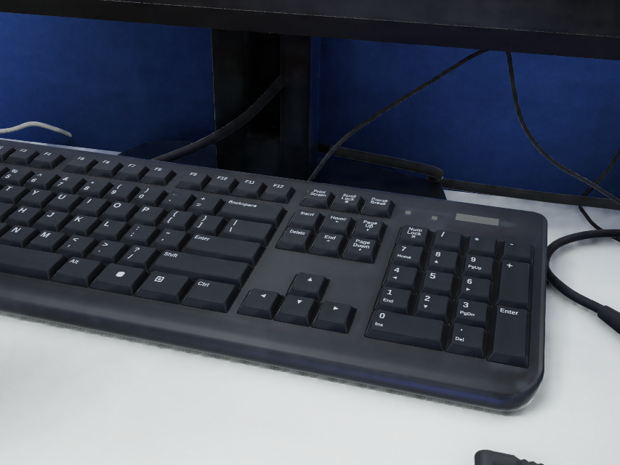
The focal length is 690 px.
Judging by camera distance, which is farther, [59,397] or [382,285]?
[382,285]

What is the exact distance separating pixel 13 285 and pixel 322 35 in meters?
0.211

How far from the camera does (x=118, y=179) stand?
17.82 inches

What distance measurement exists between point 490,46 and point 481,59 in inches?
6.14

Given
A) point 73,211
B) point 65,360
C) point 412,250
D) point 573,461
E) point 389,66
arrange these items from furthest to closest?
point 389,66, point 73,211, point 412,250, point 65,360, point 573,461

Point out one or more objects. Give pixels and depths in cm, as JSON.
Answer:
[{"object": "black keyboard", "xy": [307, 291], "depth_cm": 35.0}]

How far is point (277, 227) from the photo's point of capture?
403 mm

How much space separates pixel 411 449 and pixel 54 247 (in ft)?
0.740

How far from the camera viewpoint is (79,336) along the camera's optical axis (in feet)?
1.160

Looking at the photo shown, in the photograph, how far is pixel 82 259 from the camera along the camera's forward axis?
376 millimetres

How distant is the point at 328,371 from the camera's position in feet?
1.051

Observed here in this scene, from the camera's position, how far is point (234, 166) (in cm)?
51.8

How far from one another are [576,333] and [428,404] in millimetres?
105

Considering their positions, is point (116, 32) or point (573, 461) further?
point (116, 32)

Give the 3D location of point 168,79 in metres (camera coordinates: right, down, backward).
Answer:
(-0.119, -0.128, -0.583)

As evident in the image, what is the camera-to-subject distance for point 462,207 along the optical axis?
41.8cm

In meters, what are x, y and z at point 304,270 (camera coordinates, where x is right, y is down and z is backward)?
(-0.003, 0.020, -0.369)

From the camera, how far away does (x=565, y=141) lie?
20.28 inches
